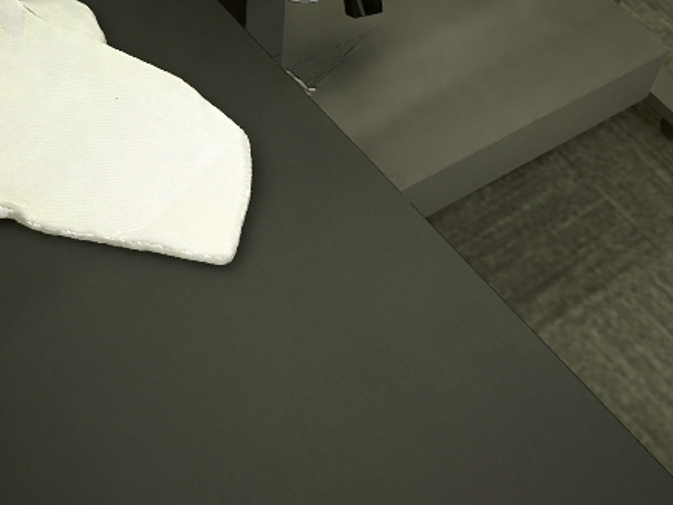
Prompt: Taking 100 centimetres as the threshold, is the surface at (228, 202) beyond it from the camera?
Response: No.

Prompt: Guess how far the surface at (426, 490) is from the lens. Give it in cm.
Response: 66.0

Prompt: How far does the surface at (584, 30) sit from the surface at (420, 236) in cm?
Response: 102.5

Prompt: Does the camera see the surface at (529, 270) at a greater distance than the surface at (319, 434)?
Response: Yes.

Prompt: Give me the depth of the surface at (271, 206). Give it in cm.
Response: 78.3

